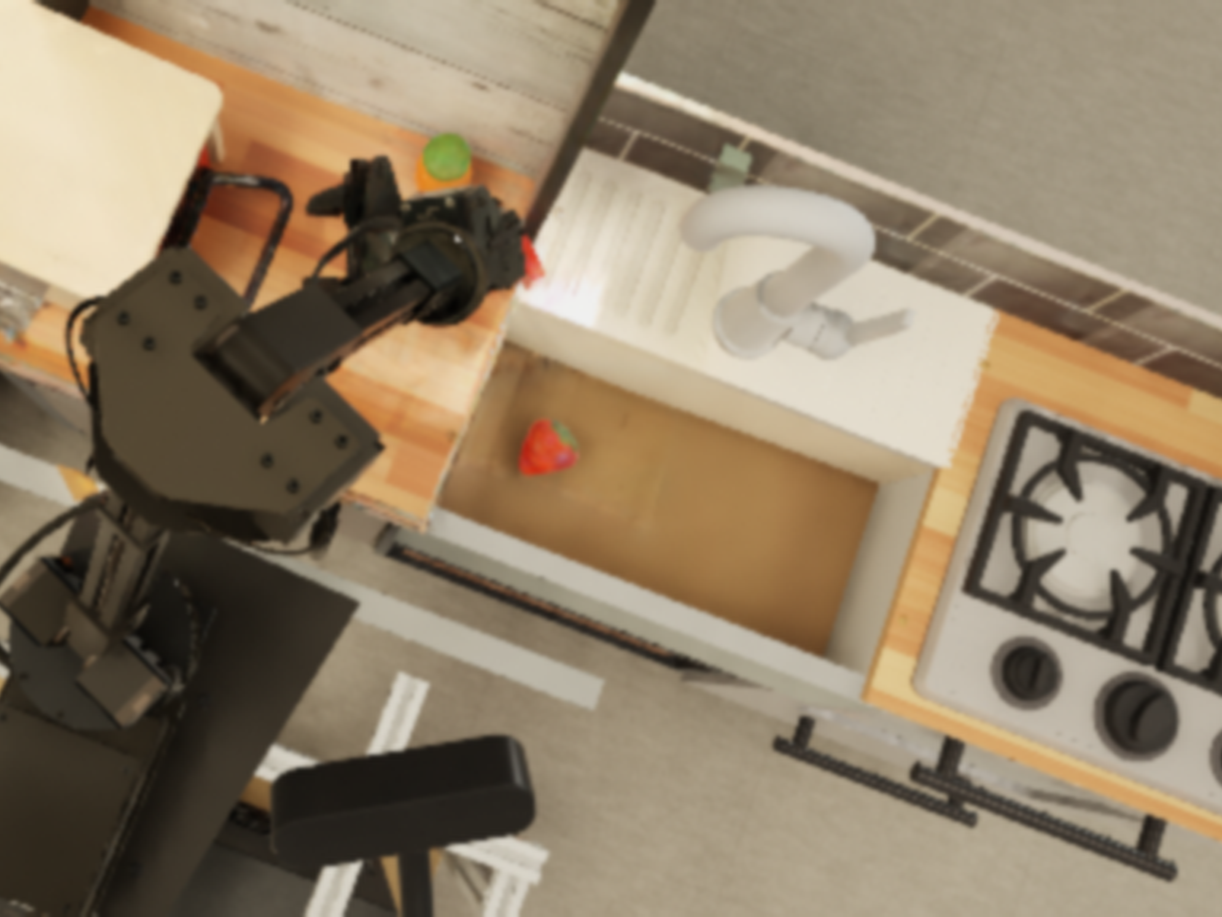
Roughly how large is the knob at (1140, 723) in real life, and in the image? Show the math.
Real size ≈ 4.7 cm
Edge pixels: (1140, 681), (1140, 754)
Size in the image = 754 − 681 = 73 px
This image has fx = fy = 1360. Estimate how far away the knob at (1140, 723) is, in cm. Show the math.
Depth = focal length × real size / size in the image = 1360 × 4.7 / 73 = 87.6 cm
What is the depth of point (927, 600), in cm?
90.8
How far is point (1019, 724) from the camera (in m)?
0.889
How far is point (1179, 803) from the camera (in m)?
0.902
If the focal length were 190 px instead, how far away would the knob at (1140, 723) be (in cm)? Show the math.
Depth = focal length × real size / size in the image = 190 × 4.7 / 73 = 12.2 cm
